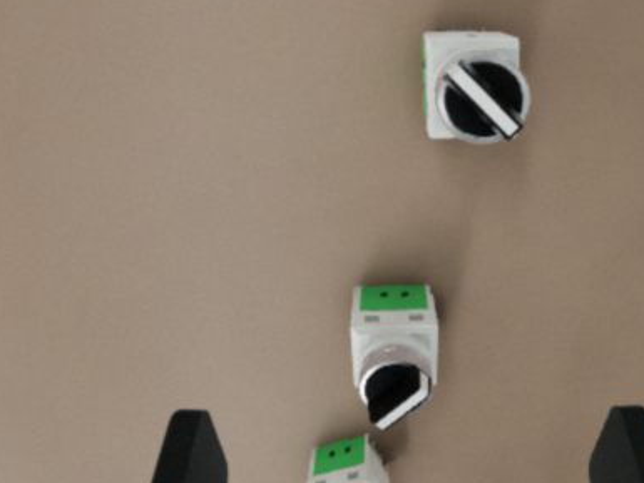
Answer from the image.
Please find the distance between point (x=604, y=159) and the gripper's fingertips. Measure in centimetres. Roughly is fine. About 17 centimetres.
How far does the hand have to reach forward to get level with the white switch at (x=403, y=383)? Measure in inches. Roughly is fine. About 3 inches.
